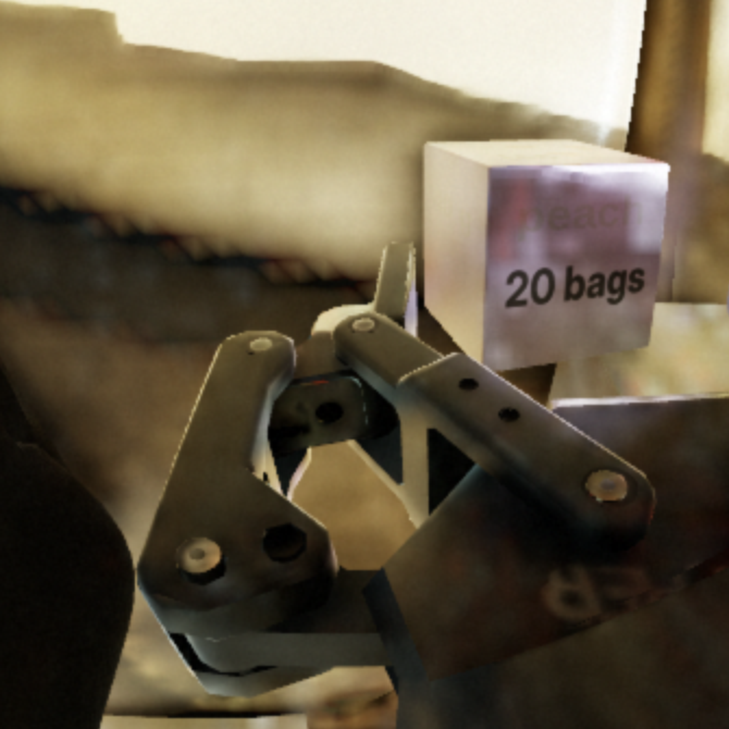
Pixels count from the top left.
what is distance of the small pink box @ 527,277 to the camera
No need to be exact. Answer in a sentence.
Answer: The small pink box @ 527,277 sits about 6in away.
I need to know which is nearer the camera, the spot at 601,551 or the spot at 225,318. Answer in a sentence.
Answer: That's the spot at 601,551.
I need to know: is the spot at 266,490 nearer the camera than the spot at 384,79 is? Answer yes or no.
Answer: yes
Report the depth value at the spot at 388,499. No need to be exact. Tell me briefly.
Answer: Around 11in.
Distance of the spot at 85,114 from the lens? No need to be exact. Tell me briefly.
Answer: About 7in.
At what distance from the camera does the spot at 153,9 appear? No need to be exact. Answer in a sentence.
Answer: The spot at 153,9 sits about 7in away.
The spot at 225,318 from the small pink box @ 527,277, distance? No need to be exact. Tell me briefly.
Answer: Best guess: 4in.
